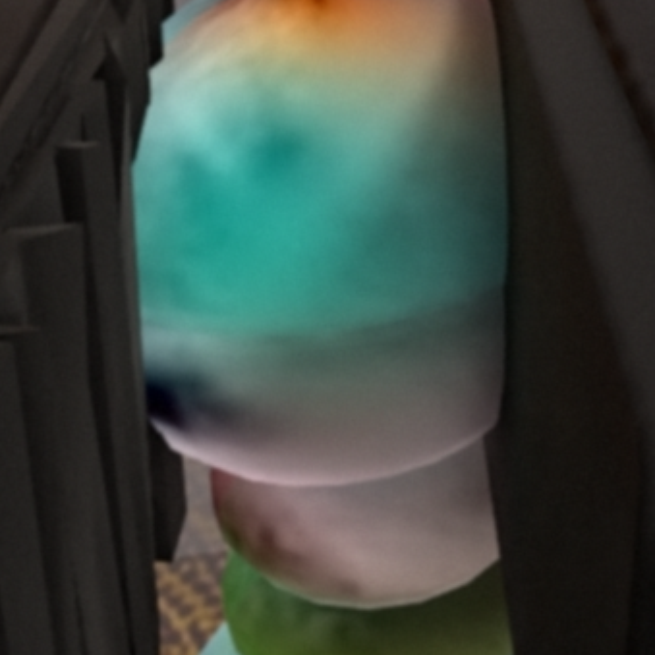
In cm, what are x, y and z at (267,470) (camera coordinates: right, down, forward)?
(-0.3, 0.7, 7.1)

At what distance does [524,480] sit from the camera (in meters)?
0.062

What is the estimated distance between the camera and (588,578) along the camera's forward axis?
0.148 ft

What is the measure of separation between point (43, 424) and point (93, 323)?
0.012m

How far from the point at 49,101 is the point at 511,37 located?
0.066 ft

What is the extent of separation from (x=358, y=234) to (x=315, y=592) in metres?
0.024

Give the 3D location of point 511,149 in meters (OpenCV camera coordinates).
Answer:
(0.008, -0.007, 0.064)

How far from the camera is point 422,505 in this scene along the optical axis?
7.8 cm

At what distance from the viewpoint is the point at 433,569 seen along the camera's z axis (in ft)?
0.258

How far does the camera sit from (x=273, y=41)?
66 millimetres

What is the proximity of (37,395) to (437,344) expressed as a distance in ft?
0.093

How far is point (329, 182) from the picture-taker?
63 mm

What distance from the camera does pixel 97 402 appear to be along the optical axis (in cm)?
5.5

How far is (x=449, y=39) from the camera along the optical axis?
0.221 feet

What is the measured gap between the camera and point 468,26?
0.225 feet

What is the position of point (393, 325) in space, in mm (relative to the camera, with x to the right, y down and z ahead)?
(3, 0, 67)
